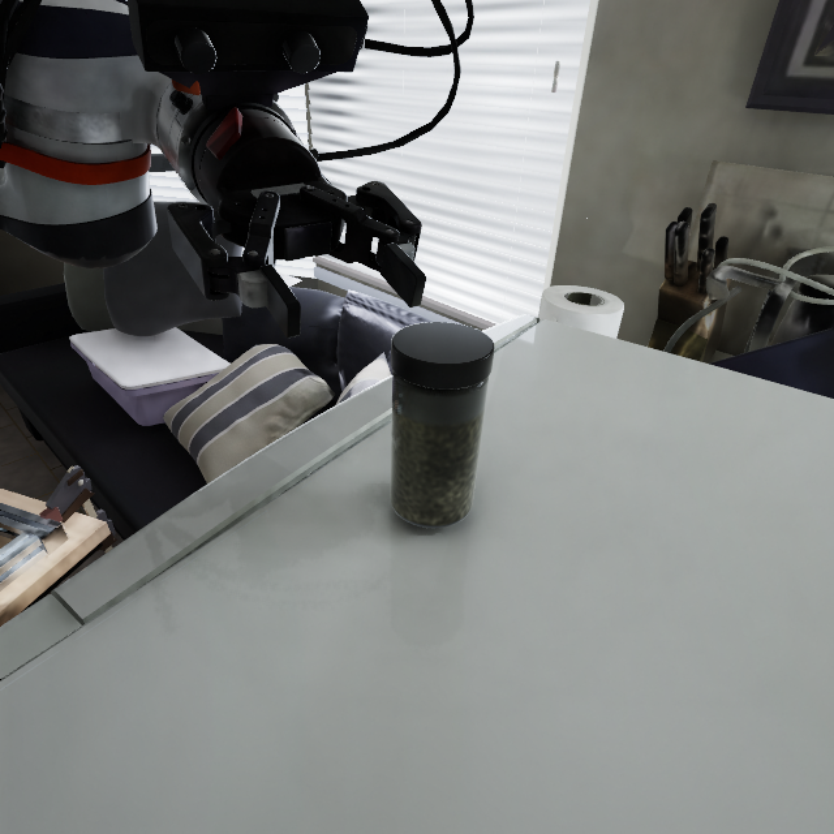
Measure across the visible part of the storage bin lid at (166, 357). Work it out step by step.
True size ≈ 39.9 cm
Edges: (90, 359), (219, 357)
Size in the image = √((219 − 90)² + (359 − 357)²) = 129 px
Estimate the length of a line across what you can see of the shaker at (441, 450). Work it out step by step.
True size ≈ 4.1 cm
Edges: (391, 447), (479, 453)
Size in the image = √((479 − 391)² + (453 − 447)²) = 88 px
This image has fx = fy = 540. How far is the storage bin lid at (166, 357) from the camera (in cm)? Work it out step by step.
Depth = focal length × true size / size in the image = 540 × 39.9 / 129 = 167.0 cm
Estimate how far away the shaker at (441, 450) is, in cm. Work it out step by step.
Depth = focal length × true size / size in the image = 540 × 4.1 / 88 = 25.2 cm
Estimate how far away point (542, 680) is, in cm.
20.3
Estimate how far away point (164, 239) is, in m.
1.61
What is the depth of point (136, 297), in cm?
171.6
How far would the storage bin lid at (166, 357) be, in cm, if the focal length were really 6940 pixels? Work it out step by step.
Depth = focal length × true size / size in the image = 6940 × 39.9 / 129 = 2146.6 cm
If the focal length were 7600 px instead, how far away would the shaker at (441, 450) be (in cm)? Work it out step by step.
Depth = focal length × true size / size in the image = 7600 × 4.1 / 88 = 354.1 cm
